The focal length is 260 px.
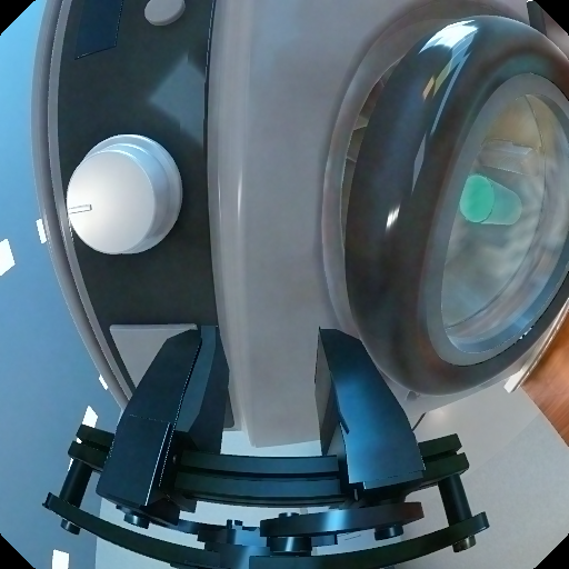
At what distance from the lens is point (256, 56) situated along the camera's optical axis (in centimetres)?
6.2

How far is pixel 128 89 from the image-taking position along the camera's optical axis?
6.8 cm

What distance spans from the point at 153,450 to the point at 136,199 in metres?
0.075

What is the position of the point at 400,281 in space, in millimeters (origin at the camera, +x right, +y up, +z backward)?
(40, 1, -84)

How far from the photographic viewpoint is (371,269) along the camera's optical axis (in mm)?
87

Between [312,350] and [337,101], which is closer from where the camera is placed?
[337,101]

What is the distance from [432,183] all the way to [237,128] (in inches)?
2.57

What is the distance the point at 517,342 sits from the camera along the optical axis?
14.7 cm

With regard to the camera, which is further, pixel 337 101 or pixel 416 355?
pixel 416 355

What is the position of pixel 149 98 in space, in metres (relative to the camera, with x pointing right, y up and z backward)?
(-0.052, 0.072, -0.073)

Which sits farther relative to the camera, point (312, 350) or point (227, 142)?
point (312, 350)

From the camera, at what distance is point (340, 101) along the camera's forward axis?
0.075 m

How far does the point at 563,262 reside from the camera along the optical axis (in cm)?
12.4

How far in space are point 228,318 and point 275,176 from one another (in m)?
0.076

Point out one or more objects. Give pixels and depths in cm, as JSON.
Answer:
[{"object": "washing machine dial", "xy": [122, 203], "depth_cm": 7.5}]

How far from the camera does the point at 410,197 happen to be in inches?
2.73

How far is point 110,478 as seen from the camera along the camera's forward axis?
3.1cm

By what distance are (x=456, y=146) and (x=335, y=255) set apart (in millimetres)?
83
